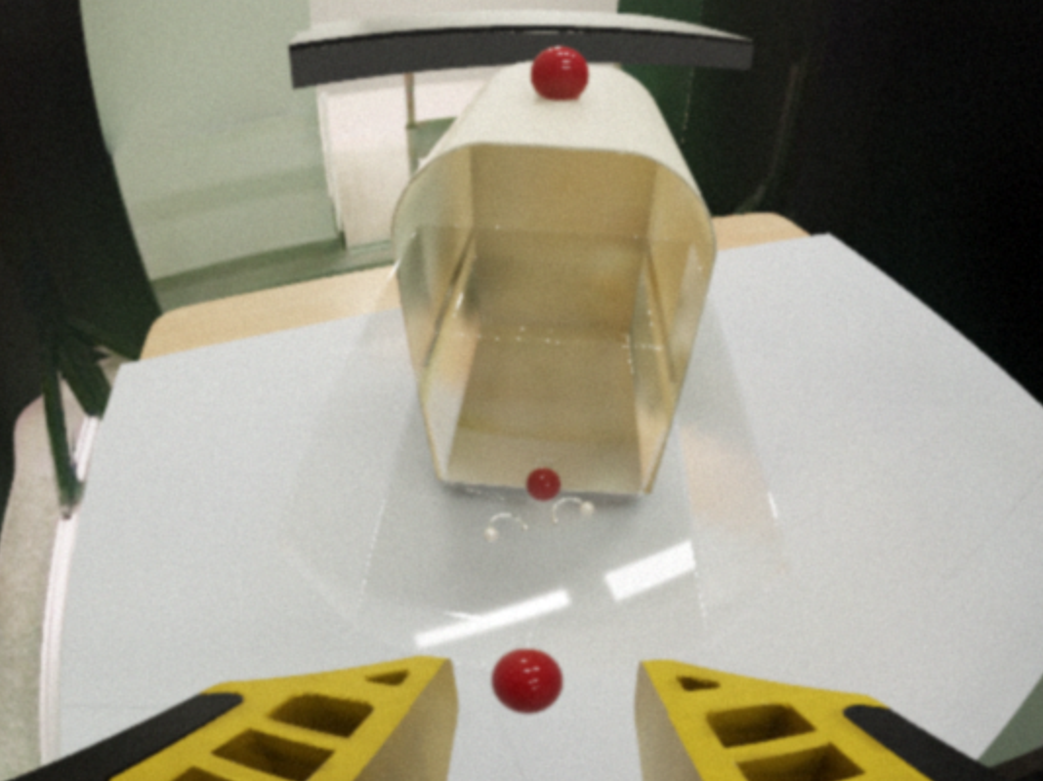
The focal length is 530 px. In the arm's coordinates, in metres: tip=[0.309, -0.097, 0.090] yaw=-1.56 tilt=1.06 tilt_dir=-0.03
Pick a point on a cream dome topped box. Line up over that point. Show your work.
Cream dome topped box: pixel (471, 407)
Where the gripper would land: (534, 769)
Error right in the image ~ -0.032 m
Error up in the image ~ 0.127 m
Image right, in the arm's axes = (cos(yaw), sin(yaw)) = (cos(-1.56), sin(-1.56)) = (0.011, -1.000)
Image up, in the arm's axes = (-sin(yaw), cos(yaw)) = (1.000, 0.011)
Move = error right * image right + error up * image up = -0.032 * (0.011, -1.000) + 0.127 * (1.000, 0.011) = (0.127, 0.033) m
New position = tip + move = (0.309, -0.097) + (0.127, 0.033) = (0.436, -0.064) m
Distance to move = sqrt(0.127**2 + 0.033**2) = 0.131 m
Lined up before moving (within 0.02 m)? 0.131 >= 0.02, so no
